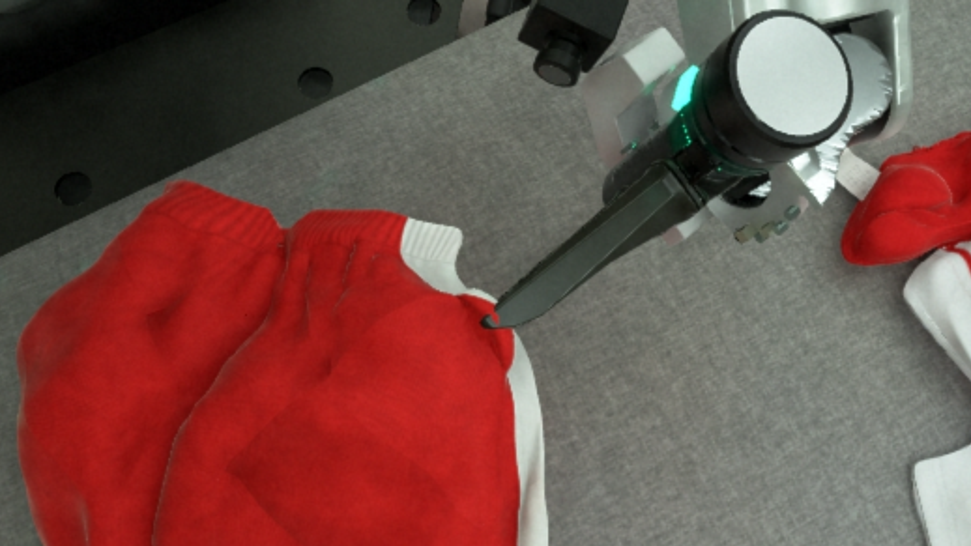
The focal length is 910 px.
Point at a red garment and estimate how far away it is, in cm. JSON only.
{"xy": [320, 417], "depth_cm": 30.7}
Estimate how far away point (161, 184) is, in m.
0.519
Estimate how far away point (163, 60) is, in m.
0.714
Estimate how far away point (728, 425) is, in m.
0.462
